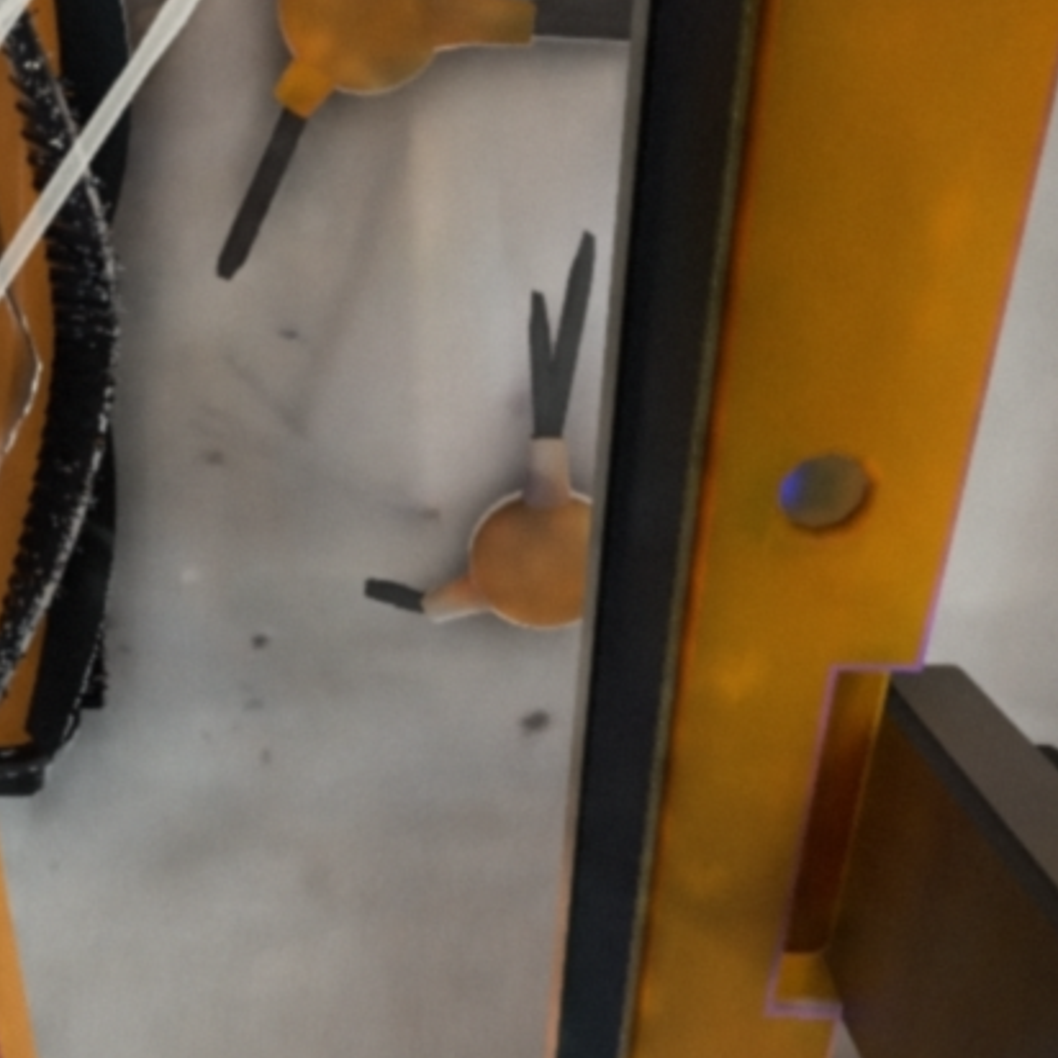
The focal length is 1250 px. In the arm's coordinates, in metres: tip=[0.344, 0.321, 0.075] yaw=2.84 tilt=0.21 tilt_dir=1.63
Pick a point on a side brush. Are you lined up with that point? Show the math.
Side brush: at (381, 37)
Spot straight below the gripper: (316, 176)
Gap right in the picture ~ 0.010 m
Gap up in the picture ~ 0.025 m
Picture right, in the arm's axes = (cos(yaw), sin(yaw)) = (cos(2.84), sin(2.84)) = (-0.955, 0.297)
Picture up, in the arm's axes = (-sin(yaw), cos(yaw)) = (-0.297, -0.955)
Move = gap right * picture right + gap up * picture up = 0.010 * (-0.955, 0.297) + 0.025 * (-0.297, -0.955) = (-0.017, -0.021) m
New position = tip + move = (0.344, 0.321) + (-0.017, -0.021) = (0.327, 0.300) m
Distance to move = sqrt((-0.017)**2 + (-0.021)**2) = 0.027 m
Lined up (within 0.02 m)? 0.027 >= 0.02, so no
